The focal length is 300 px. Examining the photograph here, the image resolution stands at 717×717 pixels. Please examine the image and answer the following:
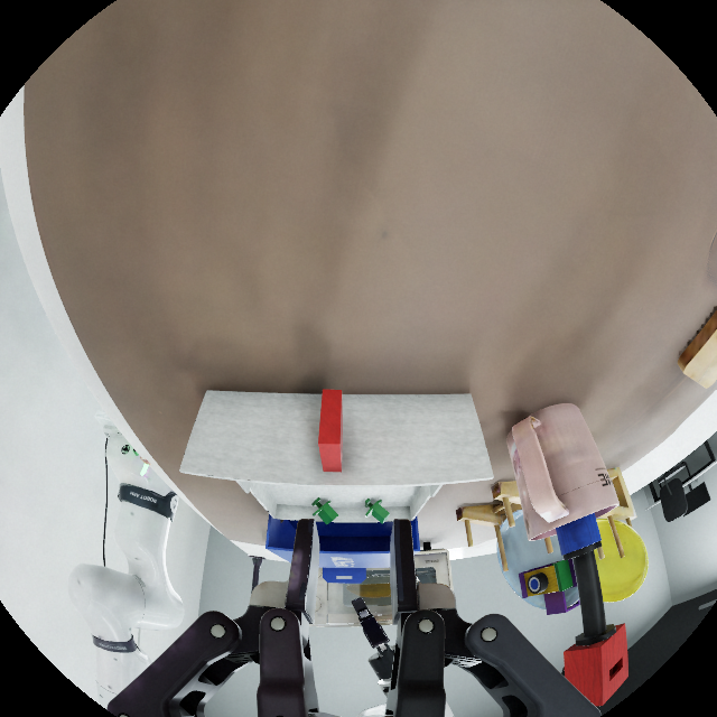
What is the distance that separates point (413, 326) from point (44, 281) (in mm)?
246

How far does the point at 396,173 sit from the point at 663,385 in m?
0.36

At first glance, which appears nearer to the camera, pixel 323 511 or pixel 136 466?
pixel 323 511

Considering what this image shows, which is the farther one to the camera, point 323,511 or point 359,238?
point 323,511

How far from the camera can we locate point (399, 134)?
86mm

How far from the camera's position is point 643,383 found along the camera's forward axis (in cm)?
19.8

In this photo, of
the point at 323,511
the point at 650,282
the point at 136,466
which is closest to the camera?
the point at 650,282

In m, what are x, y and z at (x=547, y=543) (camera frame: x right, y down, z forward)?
(0.241, 0.237, 0.275)

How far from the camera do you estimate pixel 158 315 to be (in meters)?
0.14

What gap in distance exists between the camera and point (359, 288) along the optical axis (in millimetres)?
135

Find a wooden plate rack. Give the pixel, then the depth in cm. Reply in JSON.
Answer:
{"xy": [505, 494], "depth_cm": 31.7}

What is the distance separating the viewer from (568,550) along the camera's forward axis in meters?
0.15

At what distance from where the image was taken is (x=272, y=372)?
0.18m

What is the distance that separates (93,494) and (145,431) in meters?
0.95

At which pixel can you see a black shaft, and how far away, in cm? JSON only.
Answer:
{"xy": [588, 582], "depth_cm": 12.6}

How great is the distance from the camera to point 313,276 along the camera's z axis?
0.13 m

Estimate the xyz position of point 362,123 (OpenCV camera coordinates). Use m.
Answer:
(0.001, -0.084, 0.083)

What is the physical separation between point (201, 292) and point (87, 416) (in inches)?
40.34

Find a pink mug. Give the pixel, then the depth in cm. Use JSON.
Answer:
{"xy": [537, 446], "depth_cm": 17.4}

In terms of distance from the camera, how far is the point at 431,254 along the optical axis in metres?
0.12
